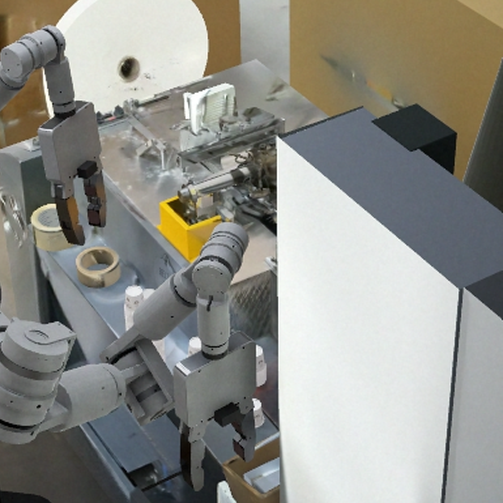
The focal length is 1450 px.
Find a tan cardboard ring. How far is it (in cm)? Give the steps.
Location: (84, 263)
Edge pixels: (77, 267), (120, 267)
Span in the image = 120 - 77 = 43 px
Physical span ~ 9.9 cm
Distance = focal length * physical span / span in the image = 1450 * 9.9 / 43 = 333.8 cm
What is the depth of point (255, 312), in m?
3.109
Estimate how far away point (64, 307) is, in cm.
369.1
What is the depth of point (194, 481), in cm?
263.1
